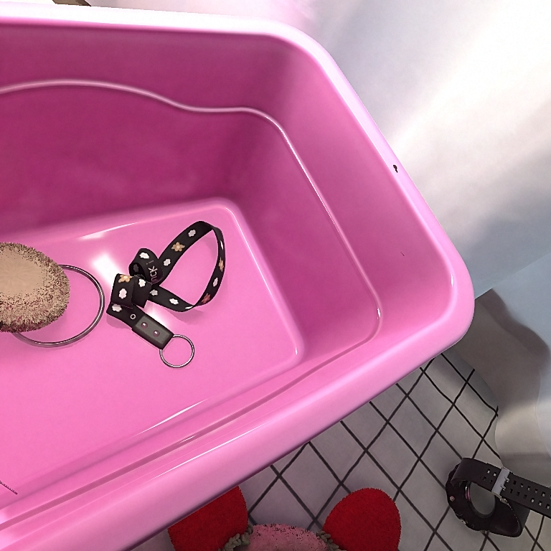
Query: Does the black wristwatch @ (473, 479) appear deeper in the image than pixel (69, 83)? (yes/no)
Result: yes
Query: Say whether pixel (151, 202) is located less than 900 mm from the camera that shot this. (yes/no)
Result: yes
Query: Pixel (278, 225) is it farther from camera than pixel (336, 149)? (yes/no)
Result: yes
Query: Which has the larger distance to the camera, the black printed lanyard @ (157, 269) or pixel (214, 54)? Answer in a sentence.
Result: Of the black printed lanyard @ (157, 269) and pixel (214, 54), the more remote from the camera is the black printed lanyard @ (157, 269).
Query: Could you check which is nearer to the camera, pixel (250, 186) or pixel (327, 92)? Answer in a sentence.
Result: Pixel (250, 186) and pixel (327, 92) differ in depth, and the closer of them is pixel (327, 92).
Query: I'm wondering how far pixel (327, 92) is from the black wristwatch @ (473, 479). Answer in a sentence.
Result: The distance from the black wristwatch @ (473, 479) to pixel (327, 92) is 354 mm.
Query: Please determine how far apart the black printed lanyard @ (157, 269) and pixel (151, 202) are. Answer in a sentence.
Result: The black printed lanyard @ (157, 269) and pixel (151, 202) are 76 mm apart.
